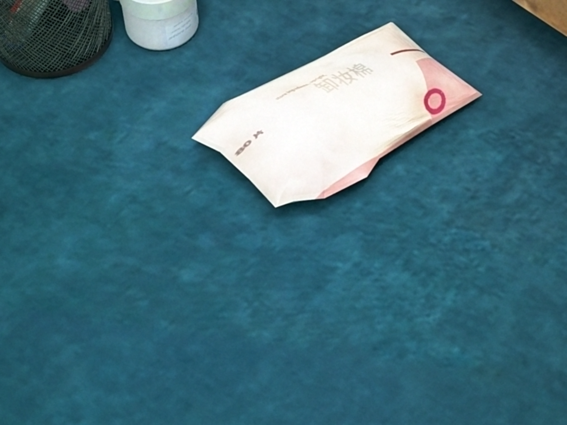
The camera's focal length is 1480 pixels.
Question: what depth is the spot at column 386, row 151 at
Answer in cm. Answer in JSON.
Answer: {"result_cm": 92.7}

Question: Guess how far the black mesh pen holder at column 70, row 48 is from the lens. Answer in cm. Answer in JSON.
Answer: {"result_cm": 98.3}

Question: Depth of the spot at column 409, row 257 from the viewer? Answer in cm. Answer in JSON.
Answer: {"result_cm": 89.7}

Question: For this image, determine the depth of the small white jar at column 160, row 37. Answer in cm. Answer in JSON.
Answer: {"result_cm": 100.0}

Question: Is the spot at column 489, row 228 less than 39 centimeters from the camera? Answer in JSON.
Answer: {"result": false}

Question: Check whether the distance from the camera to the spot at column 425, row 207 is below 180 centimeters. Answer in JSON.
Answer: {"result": true}

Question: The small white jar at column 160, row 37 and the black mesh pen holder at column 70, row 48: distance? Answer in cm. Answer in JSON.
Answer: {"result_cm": 6.1}

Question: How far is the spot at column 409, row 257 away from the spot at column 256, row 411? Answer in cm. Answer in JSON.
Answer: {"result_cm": 13.9}

